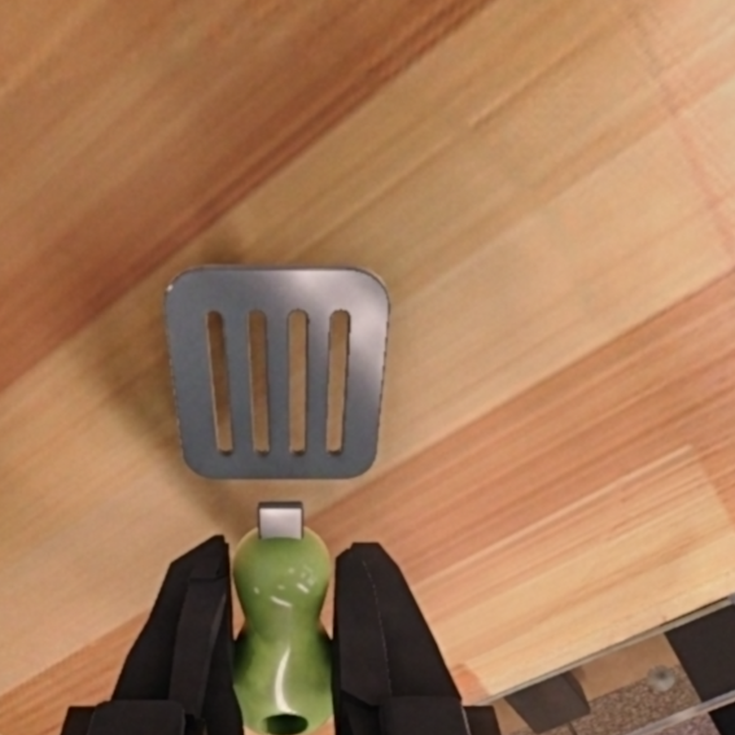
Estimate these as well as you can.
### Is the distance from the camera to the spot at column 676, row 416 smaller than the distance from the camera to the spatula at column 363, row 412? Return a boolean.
False

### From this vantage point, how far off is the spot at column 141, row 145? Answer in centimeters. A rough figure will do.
12 centimeters.

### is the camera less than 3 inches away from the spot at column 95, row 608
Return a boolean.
False

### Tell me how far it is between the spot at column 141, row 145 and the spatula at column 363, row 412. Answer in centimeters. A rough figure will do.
5 centimeters.

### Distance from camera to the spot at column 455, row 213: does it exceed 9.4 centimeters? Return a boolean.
True

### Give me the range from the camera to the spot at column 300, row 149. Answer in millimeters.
123 millimeters.

